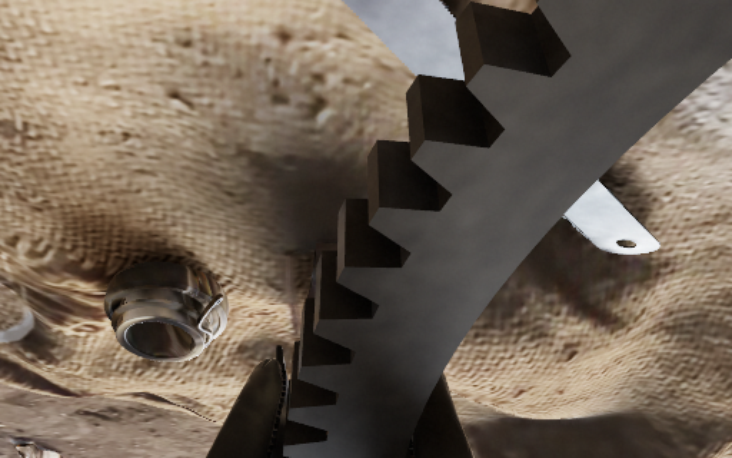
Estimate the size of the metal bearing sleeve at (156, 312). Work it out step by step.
True span ≈ 5.5 cm
Edge pixels: (105, 312), (228, 312)
Apparent span = 228 − 105 = 123 px
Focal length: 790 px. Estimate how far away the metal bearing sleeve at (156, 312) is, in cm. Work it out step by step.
Distance from the camera = focal length × true span ÷ apparent span = 790 × 5.5 ÷ 123 = 35.3 cm
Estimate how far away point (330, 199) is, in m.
0.297
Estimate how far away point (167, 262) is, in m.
0.343
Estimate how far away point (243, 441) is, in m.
0.093
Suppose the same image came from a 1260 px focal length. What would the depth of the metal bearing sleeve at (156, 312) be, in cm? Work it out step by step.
Distance from the camera = focal length × true span ÷ apparent span = 1260 × 5.5 ÷ 123 = 56.3 cm
